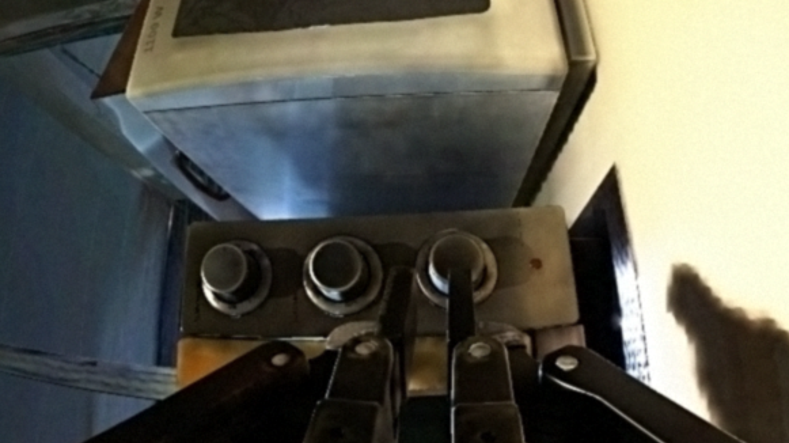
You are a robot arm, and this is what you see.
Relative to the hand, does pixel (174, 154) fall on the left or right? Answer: left
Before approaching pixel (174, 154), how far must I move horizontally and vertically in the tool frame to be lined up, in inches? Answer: left 10.0 inches, then down 1.3 inches
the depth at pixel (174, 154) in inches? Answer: 16.9 inches
